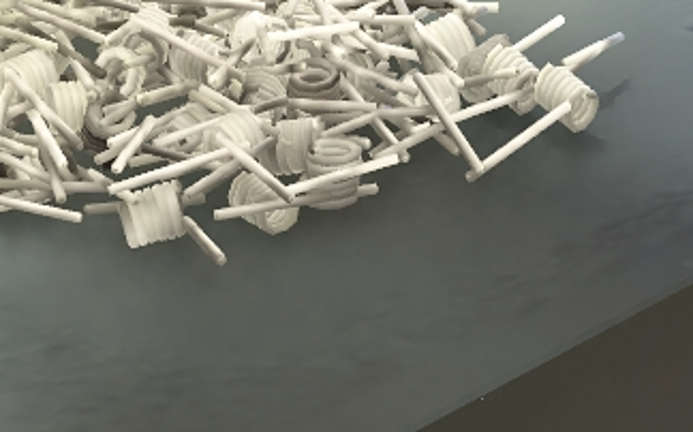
Judging by eye, the surface at [450, 82] is 40.0 cm from the camera.
The scene depth at the surface at [122, 217] is 38.1 cm.
The real-world distance between the surface at [120, 5] and the surface at [550, 24] is approximately 4.2 cm.
The real-world distance between the surface at [499, 93] and the surface at [364, 172] is approximately 2.4 cm.
